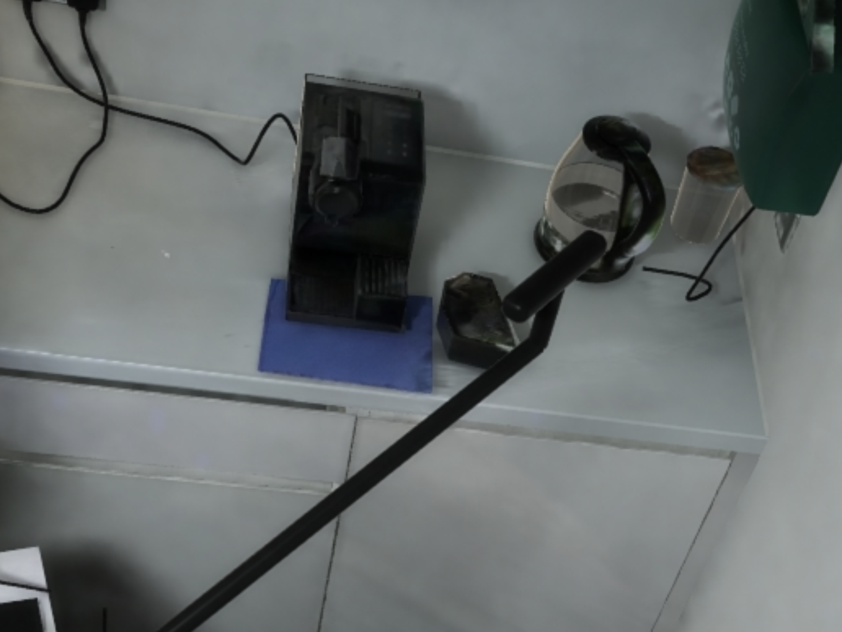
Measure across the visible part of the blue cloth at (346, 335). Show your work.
Physical size ≈ 24.7 cm
Endpoints: (264, 326), (432, 345)
Apparent size = √((432 − 264)² + (345 − 326)²) = 169 px
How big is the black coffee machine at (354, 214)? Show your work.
Physical size ≈ 37.3 cm
Endpoints: (341, 326), (370, 83)
Apparent size = √((370 − 341)² + (326 − 83)²) = 245 px
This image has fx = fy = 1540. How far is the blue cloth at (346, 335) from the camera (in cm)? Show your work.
Depth = focal length × physical size ÷ apparent size = 1540 × 24.7 ÷ 169 = 225.1 cm
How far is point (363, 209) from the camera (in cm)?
223.4
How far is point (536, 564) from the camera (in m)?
2.609
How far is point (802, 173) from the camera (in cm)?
220.5
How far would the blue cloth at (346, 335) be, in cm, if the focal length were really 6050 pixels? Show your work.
Depth = focal length × physical size ÷ apparent size = 6050 × 24.7 ÷ 169 = 884.2 cm
